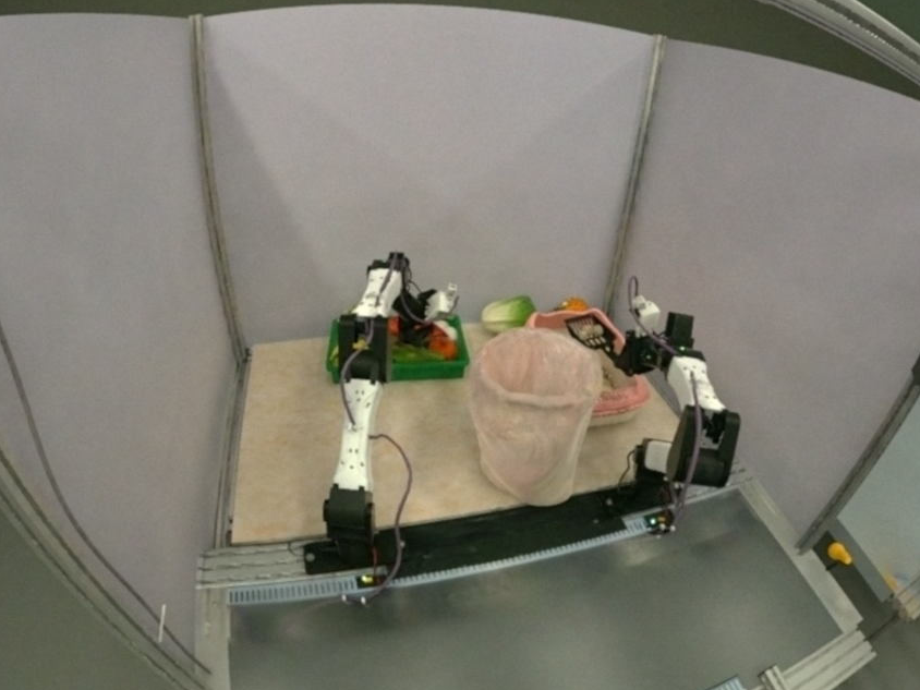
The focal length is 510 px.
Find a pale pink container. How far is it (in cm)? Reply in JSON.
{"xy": [510, 443], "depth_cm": 86.6}
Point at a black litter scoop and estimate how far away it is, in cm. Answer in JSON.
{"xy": [610, 337], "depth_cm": 125.1}
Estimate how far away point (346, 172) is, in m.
1.221
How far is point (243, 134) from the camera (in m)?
1.072
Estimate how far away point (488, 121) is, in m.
1.242
